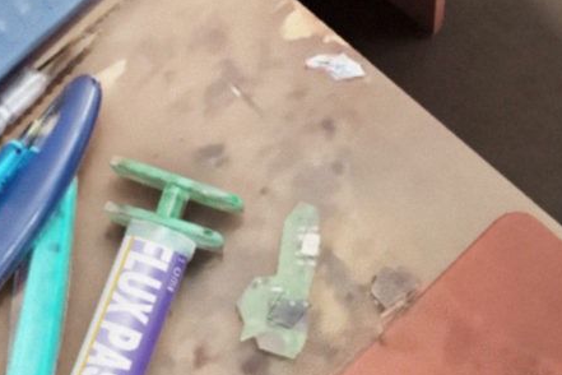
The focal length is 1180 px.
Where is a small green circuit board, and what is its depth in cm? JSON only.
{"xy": [277, 330], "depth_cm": 31.7}
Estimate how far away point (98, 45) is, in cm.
34.6
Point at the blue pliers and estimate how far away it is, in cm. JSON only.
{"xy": [3, 244], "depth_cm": 31.4}
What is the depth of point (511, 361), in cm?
31.0
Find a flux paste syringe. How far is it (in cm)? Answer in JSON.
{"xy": [112, 341], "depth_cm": 30.3}
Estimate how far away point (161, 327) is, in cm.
31.1
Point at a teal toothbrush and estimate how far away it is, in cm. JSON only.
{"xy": [45, 260], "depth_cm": 31.9}
